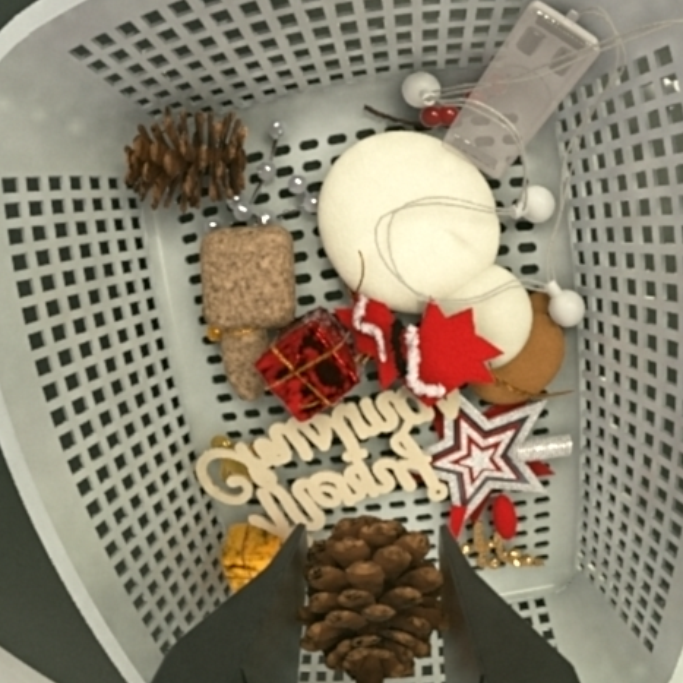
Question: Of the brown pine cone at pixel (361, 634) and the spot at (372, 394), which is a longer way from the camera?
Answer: the spot at (372, 394)

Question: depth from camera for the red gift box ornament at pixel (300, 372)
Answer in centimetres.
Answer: about 19.2 centimetres

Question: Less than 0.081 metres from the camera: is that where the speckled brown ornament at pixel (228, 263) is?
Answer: no

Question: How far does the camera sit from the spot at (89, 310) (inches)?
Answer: about 7.2 inches

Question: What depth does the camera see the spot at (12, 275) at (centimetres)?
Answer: about 14.7 centimetres

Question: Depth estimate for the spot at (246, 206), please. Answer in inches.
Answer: about 8.1 inches

